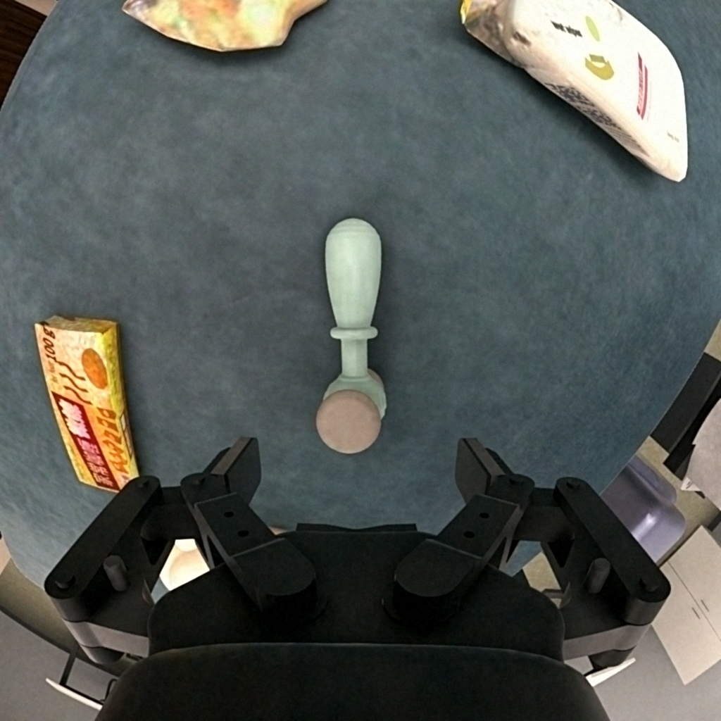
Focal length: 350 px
left/right + up/down from the gripper's centerline to the light green toy hammer at (354, 391)
=> 0.2 cm to the left, then 2.1 cm up
how far forward along the approach axis is the light green toy hammer at (354, 391) relative to the finger tips
=> ~2.9 cm
Does the yellow snack box at (88, 408) sit on the left-hand side of the gripper in this picture? Reply YES or NO.
=> YES
what's the forward distance to the yellow snack box at (88, 408) from the fingertips along the gripper's axis
=> ~6.2 cm
Which way to the point at (482, 105) from the tool tip, left or right?
=> Right
In end-effector terms, how much left/right and up/down until the tool tip points at the point at (712, 333)?
=> 39.4 cm to the right, then 5.2 cm up
Shift the hand to face the point at (333, 486): how much over and up or down?
=> 2.2 cm to the left, then 8.7 cm down
How far does the TCP still need to travel forward to reach the level of the point at (712, 333)?
=> ~11.5 cm
